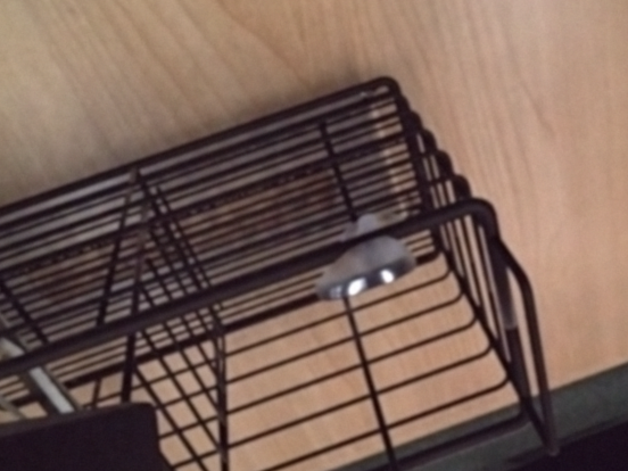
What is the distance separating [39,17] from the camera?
0.249 metres

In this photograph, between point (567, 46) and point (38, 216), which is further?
point (567, 46)

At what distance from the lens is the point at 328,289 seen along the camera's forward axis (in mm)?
97

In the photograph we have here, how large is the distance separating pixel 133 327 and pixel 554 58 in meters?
0.209

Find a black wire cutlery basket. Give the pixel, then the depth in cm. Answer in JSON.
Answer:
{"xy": [297, 264], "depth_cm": 15.8}

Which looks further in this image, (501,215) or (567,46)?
(501,215)

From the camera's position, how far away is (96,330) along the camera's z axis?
0.161 metres

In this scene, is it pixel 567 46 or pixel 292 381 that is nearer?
pixel 567 46

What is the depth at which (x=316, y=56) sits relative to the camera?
0.872ft

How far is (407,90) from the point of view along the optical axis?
0.908 ft

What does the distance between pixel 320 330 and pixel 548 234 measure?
0.124 meters

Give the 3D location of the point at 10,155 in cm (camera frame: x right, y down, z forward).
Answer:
(-11.5, -3.0, 27.2)

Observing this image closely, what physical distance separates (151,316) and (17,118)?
142 mm

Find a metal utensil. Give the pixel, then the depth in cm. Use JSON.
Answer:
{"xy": [362, 262], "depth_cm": 10.5}

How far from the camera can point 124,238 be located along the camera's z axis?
25.9 centimetres

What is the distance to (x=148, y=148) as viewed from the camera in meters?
0.276

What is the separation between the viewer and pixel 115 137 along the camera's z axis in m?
0.273

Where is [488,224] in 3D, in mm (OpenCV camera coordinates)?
(43, -3, 158)

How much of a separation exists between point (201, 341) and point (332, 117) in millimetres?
117
